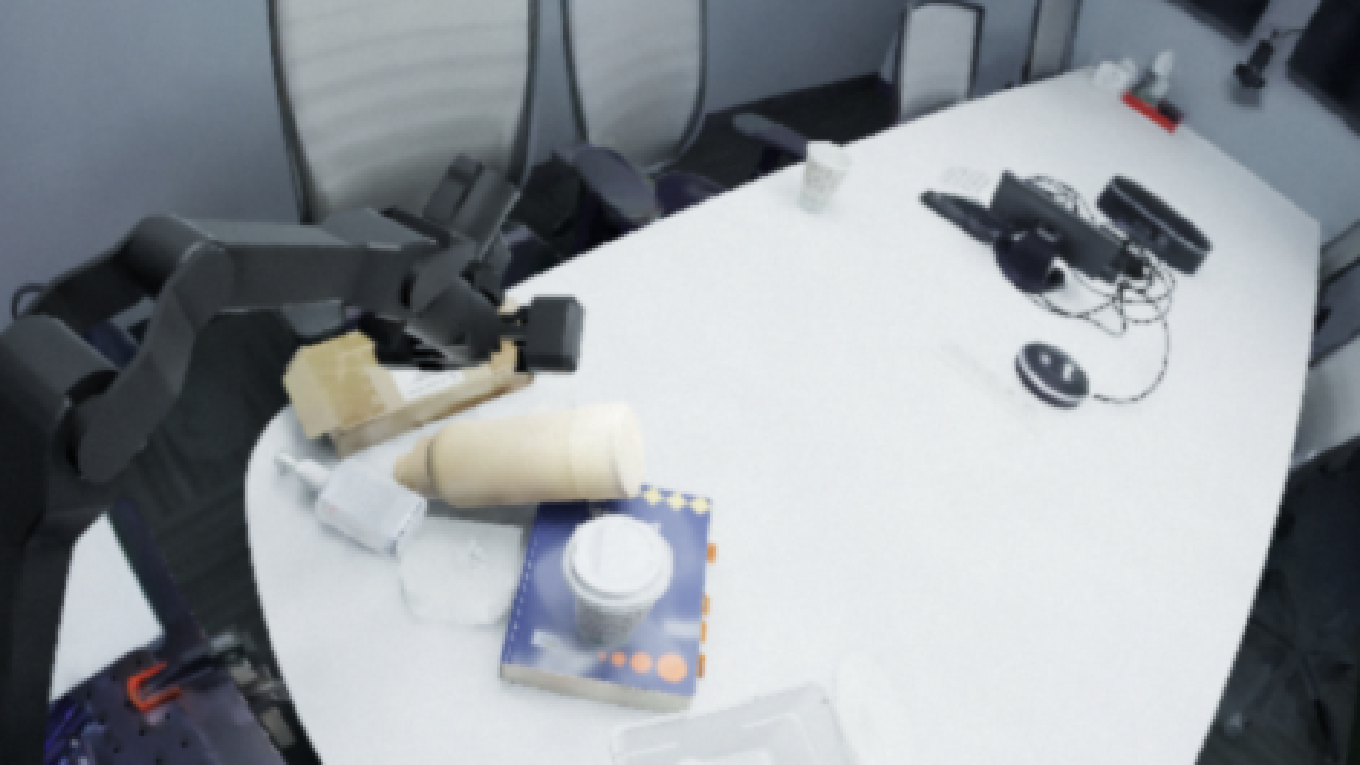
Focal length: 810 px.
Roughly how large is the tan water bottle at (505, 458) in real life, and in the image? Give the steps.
Actual size ~ 22.0 cm
Opposite edges: (427, 465), (643, 448)
Size in the image = sqrt((643 - 427)**2 + (465 - 448)**2) = 217 px
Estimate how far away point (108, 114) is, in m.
1.186
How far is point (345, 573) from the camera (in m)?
0.725
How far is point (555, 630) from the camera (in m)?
0.717
